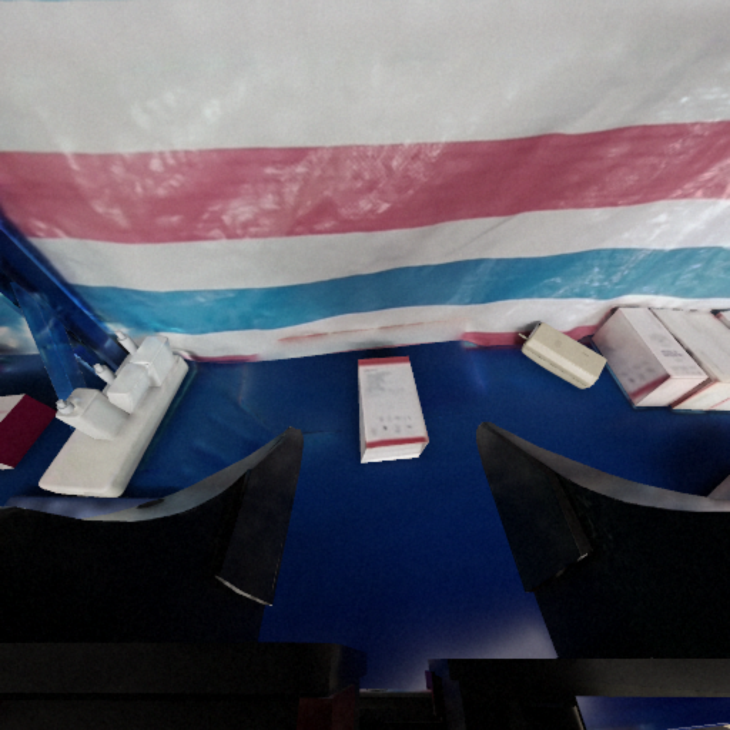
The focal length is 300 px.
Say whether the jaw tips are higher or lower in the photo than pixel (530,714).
Higher.
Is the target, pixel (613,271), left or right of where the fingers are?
Right.
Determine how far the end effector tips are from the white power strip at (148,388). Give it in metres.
~0.386 m.
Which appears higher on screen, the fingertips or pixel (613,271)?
Pixel (613,271).
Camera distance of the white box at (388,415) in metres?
~0.350 m.
